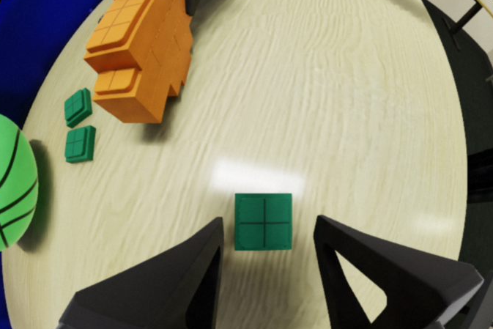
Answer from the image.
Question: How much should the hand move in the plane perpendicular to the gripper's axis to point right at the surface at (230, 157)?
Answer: 2.4 centimetres left, 1.3 centimetres up

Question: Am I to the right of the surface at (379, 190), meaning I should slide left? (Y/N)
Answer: N

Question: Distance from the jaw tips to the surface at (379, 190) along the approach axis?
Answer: 5.2 centimetres

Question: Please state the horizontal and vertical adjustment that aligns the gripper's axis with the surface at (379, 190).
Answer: 10.2 centimetres right, 1.1 centimetres down

